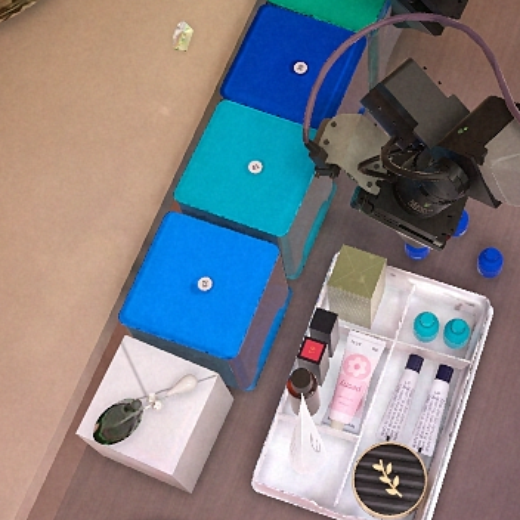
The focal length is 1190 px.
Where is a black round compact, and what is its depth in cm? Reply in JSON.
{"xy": [384, 494], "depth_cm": 112.7}
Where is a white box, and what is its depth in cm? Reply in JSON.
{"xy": [183, 433], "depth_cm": 108.4}
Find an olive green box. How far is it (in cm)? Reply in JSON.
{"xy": [352, 287], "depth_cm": 113.8}
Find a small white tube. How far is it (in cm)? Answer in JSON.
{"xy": [398, 415], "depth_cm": 117.6}
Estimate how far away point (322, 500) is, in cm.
115.2
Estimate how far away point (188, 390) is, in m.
1.092
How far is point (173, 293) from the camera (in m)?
1.121
